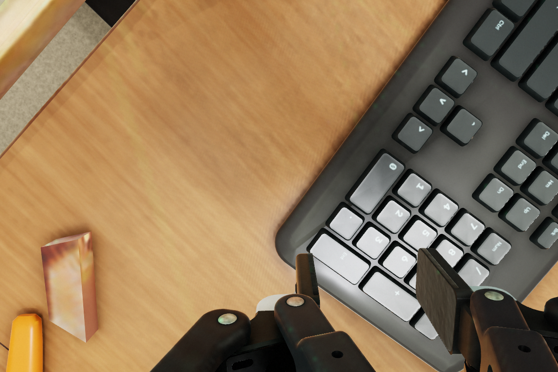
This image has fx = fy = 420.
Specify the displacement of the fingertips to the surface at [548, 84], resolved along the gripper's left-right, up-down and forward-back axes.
11.1cm right / 7.1cm up / 7.5cm forward.
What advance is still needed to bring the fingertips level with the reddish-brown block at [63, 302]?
Approximately 7.4cm.
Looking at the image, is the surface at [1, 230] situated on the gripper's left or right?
Left.
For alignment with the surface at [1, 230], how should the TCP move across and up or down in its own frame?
20.3cm left / 1.5cm down.
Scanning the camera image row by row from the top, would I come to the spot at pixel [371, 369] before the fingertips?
No.
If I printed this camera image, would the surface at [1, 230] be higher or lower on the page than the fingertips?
Higher.
